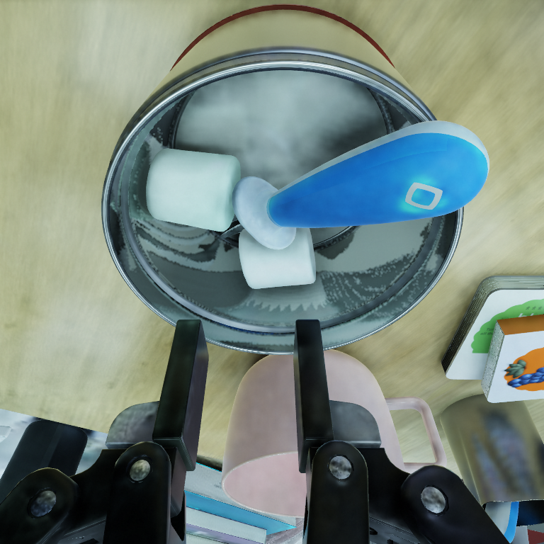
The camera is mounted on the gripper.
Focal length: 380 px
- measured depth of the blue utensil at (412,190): 89 mm
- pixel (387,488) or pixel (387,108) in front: pixel (387,488)
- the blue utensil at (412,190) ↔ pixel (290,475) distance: 304 mm
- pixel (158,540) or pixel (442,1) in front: pixel (158,540)
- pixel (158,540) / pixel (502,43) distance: 207 mm
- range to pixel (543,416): 365 mm
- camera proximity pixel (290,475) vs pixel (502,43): pixel (502,43)
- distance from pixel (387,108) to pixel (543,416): 367 mm
